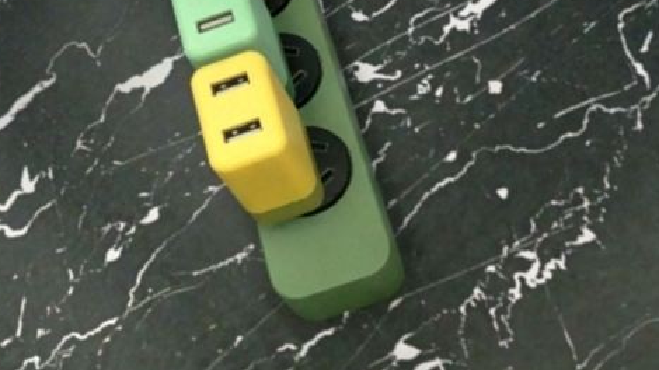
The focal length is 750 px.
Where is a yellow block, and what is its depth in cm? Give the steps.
Position in the image: (261, 180)
Edge pixels: (228, 58), (282, 221)
Apparent span = √((282 - 228)² + (221 - 58)²) = 172 px
Real span ≈ 5.7 cm
Distance from the camera = focal length × real span / apparent span = 750 × 5.7 / 172 = 24.9 cm
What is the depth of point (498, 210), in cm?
29.6
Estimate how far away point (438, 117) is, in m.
0.312
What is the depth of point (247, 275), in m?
0.301
